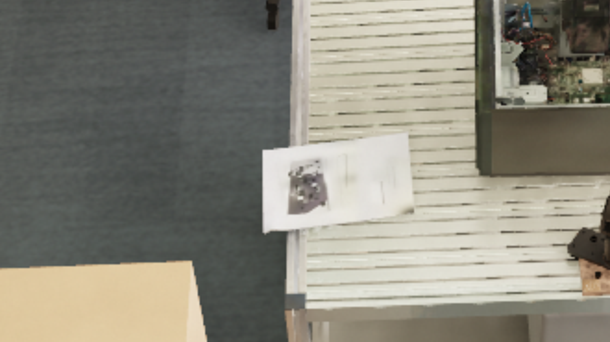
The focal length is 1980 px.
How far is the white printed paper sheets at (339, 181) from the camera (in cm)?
394.7
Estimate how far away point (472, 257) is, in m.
3.78
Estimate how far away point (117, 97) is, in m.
5.46
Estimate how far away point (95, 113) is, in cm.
542.3
